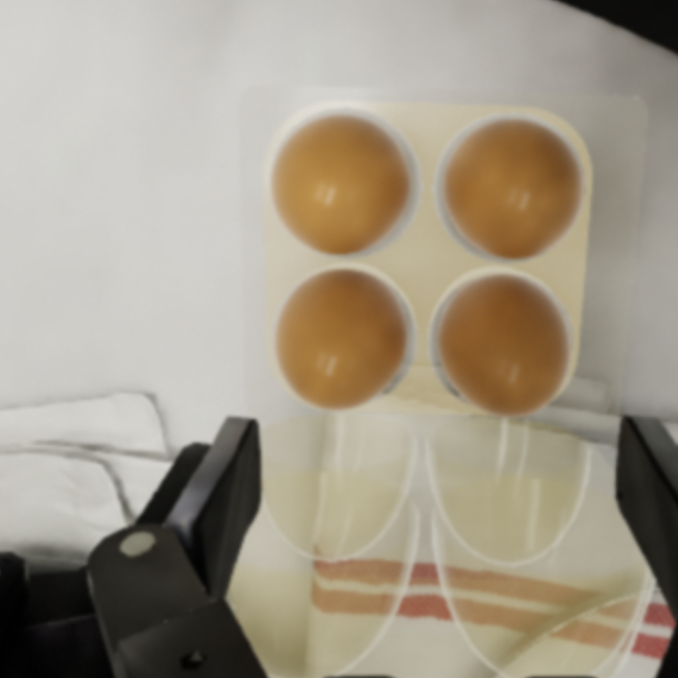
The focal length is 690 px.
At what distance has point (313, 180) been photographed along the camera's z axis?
0.582ft

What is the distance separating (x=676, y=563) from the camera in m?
0.11

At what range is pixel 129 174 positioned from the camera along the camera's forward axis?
24.3cm

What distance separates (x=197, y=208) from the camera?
0.24 m

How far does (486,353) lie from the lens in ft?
0.64

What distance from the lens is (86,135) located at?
240 mm

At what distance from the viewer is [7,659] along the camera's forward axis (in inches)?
4.06

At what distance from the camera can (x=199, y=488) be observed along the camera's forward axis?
123mm
